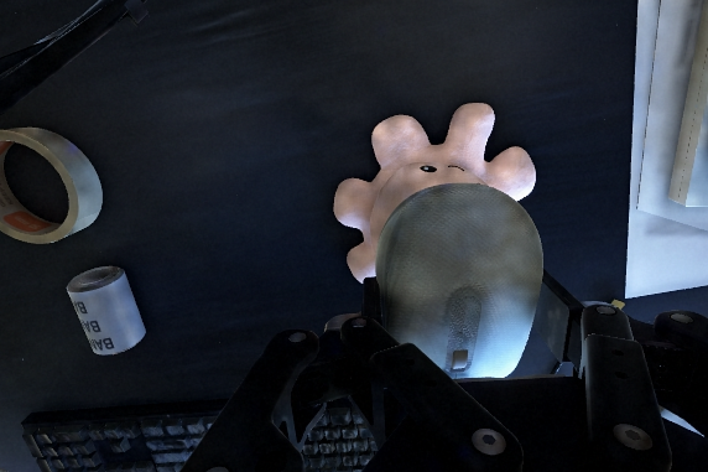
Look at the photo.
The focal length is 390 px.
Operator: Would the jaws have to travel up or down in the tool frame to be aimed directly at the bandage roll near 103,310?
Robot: down
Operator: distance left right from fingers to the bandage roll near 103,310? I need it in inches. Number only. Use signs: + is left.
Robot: +11
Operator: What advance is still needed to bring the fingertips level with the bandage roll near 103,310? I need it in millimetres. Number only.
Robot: 160
